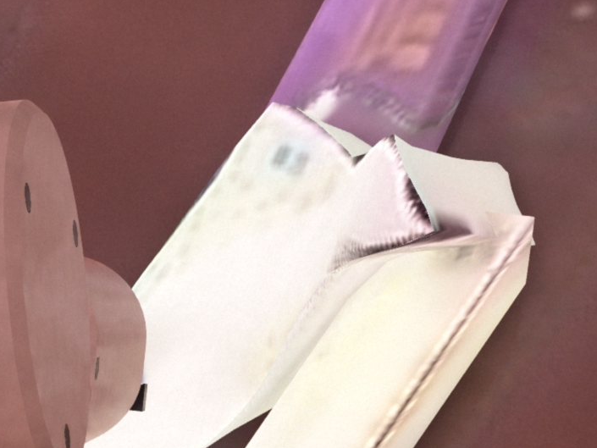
<question>Can you tell me which is farther away, the surface at (16, 224) or the surface at (287, 271)?</question>
<answer>Looks like the surface at (287, 271).</answer>
<question>Estimate how far from the lens the surface at (240, 372) is.</question>
<answer>Roughly 704 mm.</answer>
<question>What depth would a depth sensor at the camera report for the surface at (245, 342)?</question>
<answer>Looks like 707 mm.</answer>
<question>Kindly provide the distance between the surface at (456, 170) and the surface at (240, 372).</question>
<answer>Looks like 104 mm.</answer>
<question>Find the distance between the surface at (381, 443) and the camera.</question>
<answer>About 707 mm from the camera.</answer>
